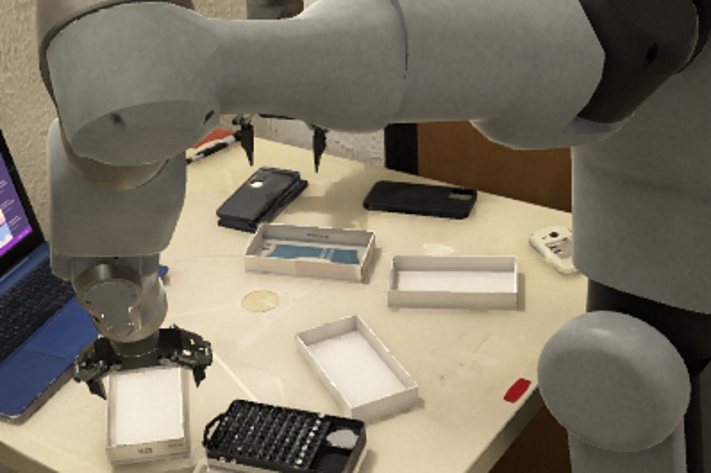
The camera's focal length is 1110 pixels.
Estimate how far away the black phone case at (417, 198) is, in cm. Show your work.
True size ≈ 16.0 cm
Opposite edges: (366, 194), (474, 204)
Apparent size = √((474 - 366)² + (204 - 194)²) = 108 px
Depth = focal length × true size / apparent size = 1110 × 16.0 / 108 = 164.4 cm
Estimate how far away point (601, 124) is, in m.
0.779
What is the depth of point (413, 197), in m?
1.622
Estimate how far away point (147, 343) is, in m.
1.102
